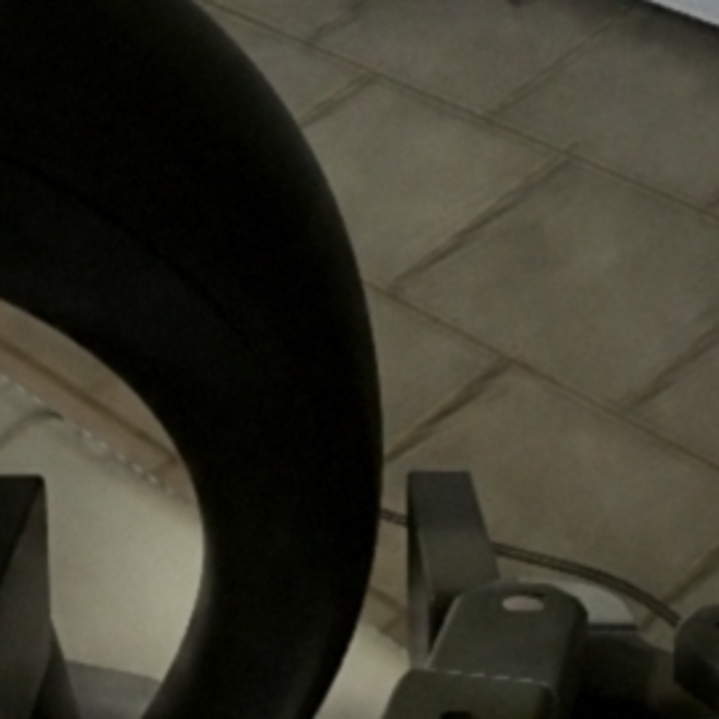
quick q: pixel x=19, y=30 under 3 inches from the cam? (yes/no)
no
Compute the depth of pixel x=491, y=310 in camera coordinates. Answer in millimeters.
around 1880 millimeters
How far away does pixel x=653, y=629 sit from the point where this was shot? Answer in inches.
around 61.2 inches
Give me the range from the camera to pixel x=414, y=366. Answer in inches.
around 72.1 inches
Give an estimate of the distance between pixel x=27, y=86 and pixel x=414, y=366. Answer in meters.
around 1.660 meters
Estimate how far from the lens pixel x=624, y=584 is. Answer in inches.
around 62.2 inches
